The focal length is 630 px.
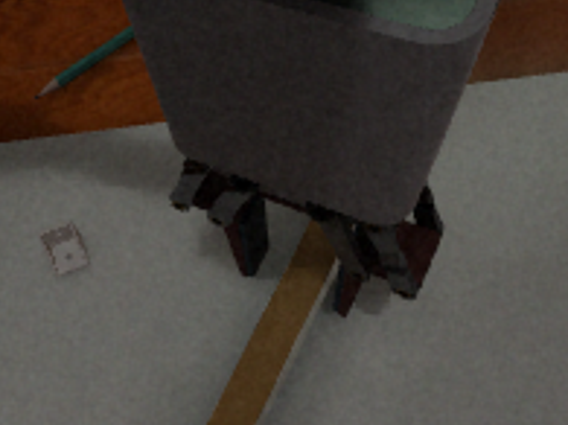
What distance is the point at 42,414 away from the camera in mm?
319

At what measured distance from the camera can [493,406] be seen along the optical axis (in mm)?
324

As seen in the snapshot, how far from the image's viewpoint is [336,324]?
344 mm

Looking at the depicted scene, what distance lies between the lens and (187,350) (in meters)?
0.337

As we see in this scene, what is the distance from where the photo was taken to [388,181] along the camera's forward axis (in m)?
0.177

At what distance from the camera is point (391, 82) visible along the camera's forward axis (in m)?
0.142

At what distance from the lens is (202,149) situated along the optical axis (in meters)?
0.204

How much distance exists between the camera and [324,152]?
0.579ft

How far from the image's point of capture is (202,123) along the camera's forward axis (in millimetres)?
190
